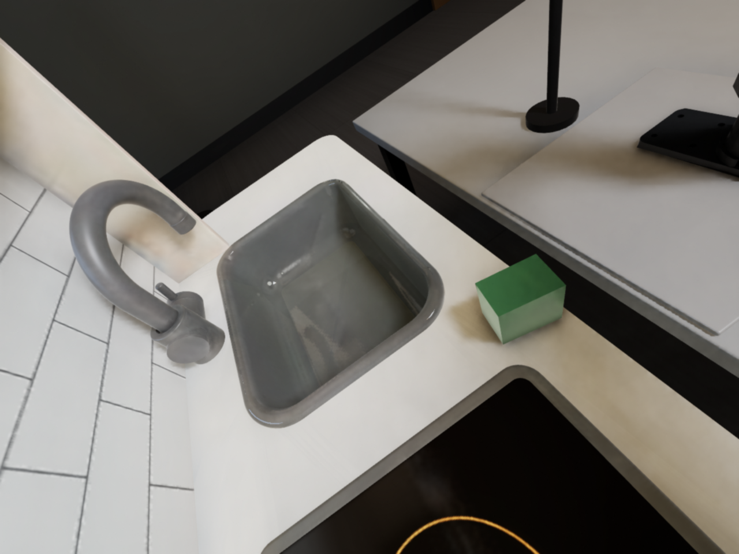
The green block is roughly 0.05 meters across.
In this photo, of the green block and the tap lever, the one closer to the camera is the green block.
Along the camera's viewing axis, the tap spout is 0.22 meters out.
